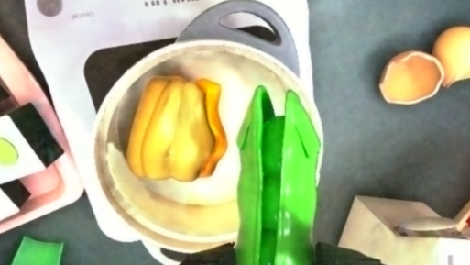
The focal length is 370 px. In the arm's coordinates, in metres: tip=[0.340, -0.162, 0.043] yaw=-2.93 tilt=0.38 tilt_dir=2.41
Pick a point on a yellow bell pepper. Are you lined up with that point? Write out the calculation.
Yellow bell pepper: pixel (155, 154)
Spot straight below the gripper: (271, 250)
Offset right in the picture: about -0.048 m
Offset up in the picture: about 0.034 m
Picture right, in the arm's axes = (cos(yaw), sin(yaw)) = (cos(-2.93), sin(-2.93)) = (-0.978, -0.210)
Picture up, in the arm's axes = (-sin(yaw), cos(yaw)) = (0.210, -0.978)
Move = offset right * picture right + offset up * picture up = -0.048 * (-0.978, -0.210) + 0.034 * (0.210, -0.978) = (0.054, -0.023) m
Goal = tip + move = (0.340, -0.162) + (0.054, -0.023) = (0.394, -0.185) m
Length of the move = sqrt(0.054^2 + (-0.023)^2) = 0.059 m
Lined up (within 0.02 m)? 0.059 >= 0.02, so no
